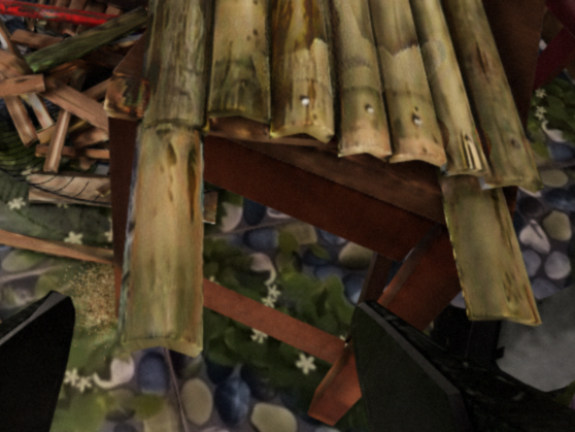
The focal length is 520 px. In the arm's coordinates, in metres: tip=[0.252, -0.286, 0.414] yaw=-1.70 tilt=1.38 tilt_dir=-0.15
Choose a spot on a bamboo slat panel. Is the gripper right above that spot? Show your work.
Bamboo slat panel: at (413, 66)
Where the gripper would land: below the image
Error right in the image ≈ 0.106 m
Error up in the image ≈ 0.152 m
Image right, in the arm's axes = (cos(yaw), sin(yaw)) = (cos(-1.70), sin(-1.70)) = (-0.129, -0.992)
Image up, in the arm's axes = (-sin(yaw), cos(yaw)) = (0.992, -0.129)
Move = error right × image right + error up × image up = 0.106 × (-0.129, -0.992) + 0.152 × (0.992, -0.129) = (0.137, -0.125) m
New position = tip + move = (0.252, -0.286) + (0.137, -0.125) = (0.389, -0.411) m
Length of the move = √(0.137² + (-0.125)²) = 0.185 m
Lined up (within 0.02 m)? 0.185 ≥ 0.02, so no
